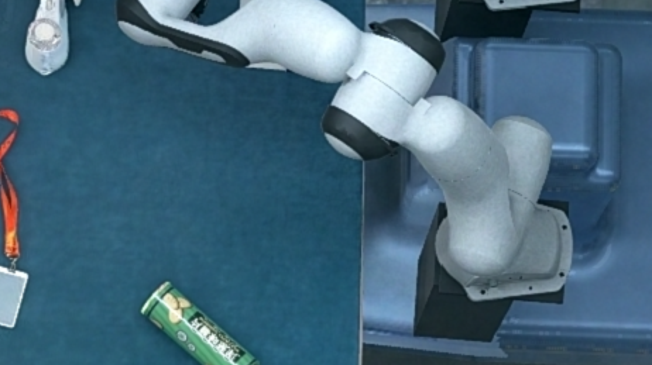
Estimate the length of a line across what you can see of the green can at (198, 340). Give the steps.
True size ≈ 6.3 cm
Endpoints: (189, 352), (215, 322)
Size in the image = √((215 − 189)² + (352 − 322)²) = 40 px
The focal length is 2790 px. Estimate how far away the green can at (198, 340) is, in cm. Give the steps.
Depth = focal length × true size ÷ size in the image = 2790 × 6.3 ÷ 40 = 439.4 cm
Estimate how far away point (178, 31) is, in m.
4.111
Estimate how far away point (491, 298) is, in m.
4.553
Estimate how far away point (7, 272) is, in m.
4.560
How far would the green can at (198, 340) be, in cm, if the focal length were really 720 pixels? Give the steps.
Depth = focal length × true size ÷ size in the image = 720 × 6.3 ÷ 40 = 113.4 cm
